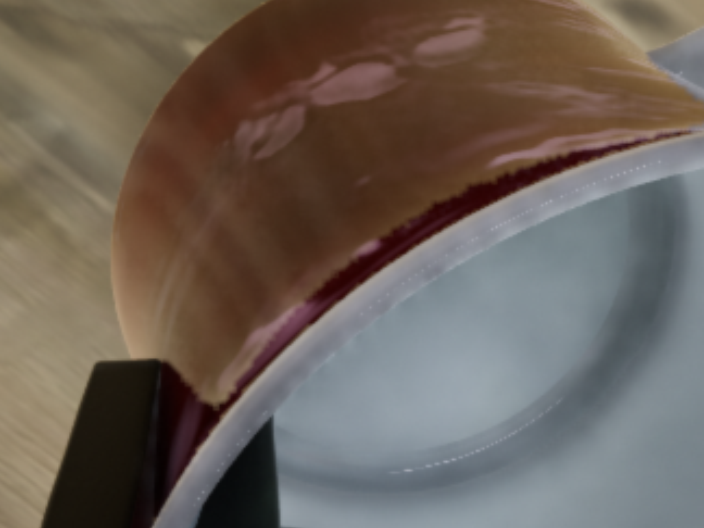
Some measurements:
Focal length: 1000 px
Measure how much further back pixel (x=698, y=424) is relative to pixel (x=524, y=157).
Roughly 7.3 cm
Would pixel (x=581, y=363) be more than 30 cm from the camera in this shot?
No
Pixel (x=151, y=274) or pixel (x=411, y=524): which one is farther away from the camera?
Pixel (x=411, y=524)
